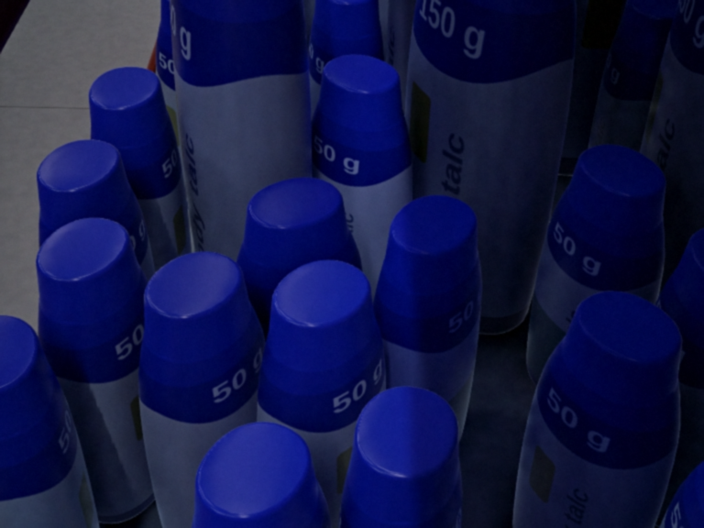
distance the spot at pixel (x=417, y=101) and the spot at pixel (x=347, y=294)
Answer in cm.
12.4 centimetres
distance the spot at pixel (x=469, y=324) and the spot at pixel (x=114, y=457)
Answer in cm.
12.3 centimetres
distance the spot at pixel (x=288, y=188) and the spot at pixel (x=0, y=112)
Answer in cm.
174.4 centimetres
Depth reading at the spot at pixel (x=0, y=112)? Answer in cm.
193.4 centimetres
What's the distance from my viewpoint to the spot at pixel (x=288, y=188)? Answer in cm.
33.1 centimetres
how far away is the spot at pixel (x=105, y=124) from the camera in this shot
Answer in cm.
36.5 centimetres
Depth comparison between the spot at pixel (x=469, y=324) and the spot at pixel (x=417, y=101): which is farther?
the spot at pixel (x=417, y=101)
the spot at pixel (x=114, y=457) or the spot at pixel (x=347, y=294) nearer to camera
the spot at pixel (x=347, y=294)
